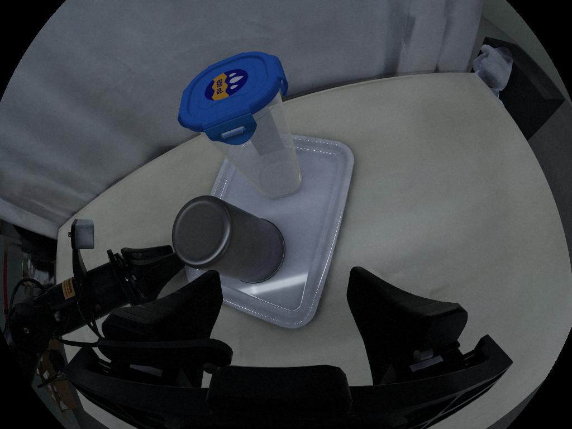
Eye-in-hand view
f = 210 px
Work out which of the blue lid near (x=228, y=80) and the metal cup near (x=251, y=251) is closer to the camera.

Between the blue lid near (x=228, y=80) and the metal cup near (x=251, y=251), the lens is nearest to the blue lid.

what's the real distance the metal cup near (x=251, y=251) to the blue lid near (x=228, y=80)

The estimated distance from the blue lid near (x=228, y=80) to the metal cup near (x=251, y=251) is 144 mm.

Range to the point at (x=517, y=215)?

The distance between the camera and the point at (x=517, y=215) comes out to 194 mm.

